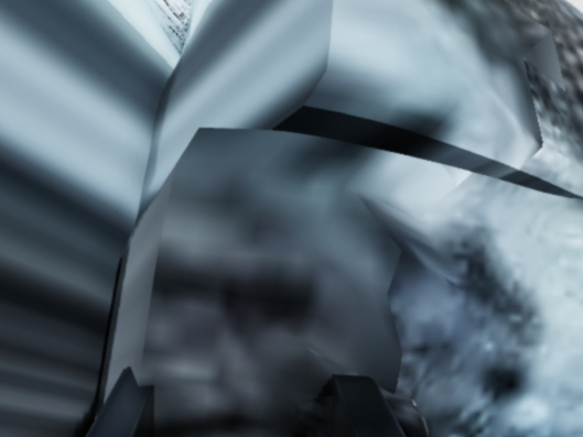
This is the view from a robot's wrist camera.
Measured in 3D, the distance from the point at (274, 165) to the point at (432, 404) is 4.6 centimeters.
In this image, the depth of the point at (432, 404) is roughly 10.4 centimeters.
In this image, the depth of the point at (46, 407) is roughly 13.6 centimeters.
